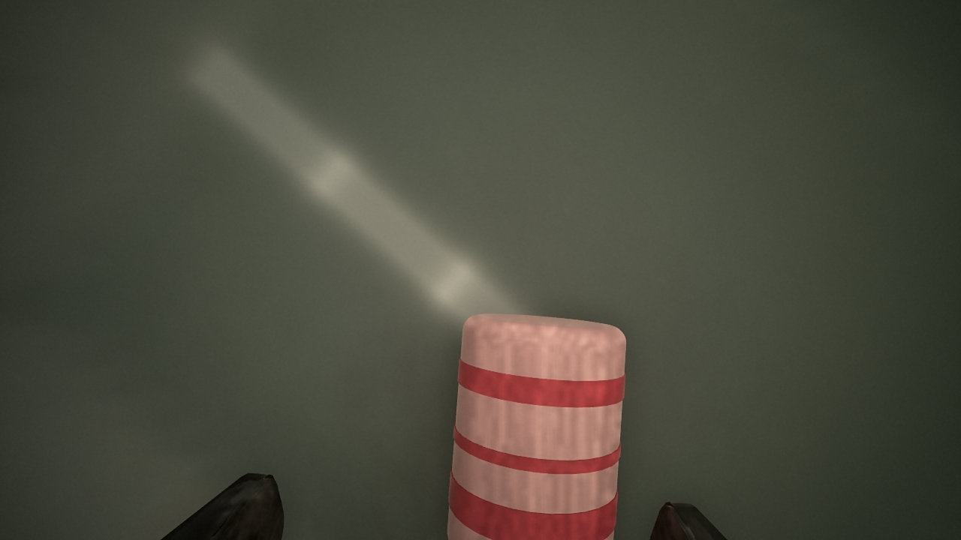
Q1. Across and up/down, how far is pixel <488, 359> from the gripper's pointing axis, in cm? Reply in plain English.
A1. In the gripper's frame, pointing the fingers straight at pixel <488, 359> calls for a shift of 0.4 cm to the right and 3.3 cm up.

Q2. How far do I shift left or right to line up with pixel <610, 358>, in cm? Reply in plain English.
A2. To be in line with pixel <610, 358>, the fingertips should slide 2.5 cm to the right.

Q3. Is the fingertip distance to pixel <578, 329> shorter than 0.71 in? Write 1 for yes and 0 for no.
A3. 0

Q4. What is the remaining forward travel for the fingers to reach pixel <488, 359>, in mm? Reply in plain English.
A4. Pixel <488, 359> lies ahead of the gripper tips, along the gripper axis, by 5 mm.

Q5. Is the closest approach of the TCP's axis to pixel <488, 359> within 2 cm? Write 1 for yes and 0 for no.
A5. 0

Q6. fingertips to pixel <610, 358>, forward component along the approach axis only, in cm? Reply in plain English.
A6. Depth-wise, along the approach, pixel <610, 358> lies in front of the fingers by 0.6 cm.

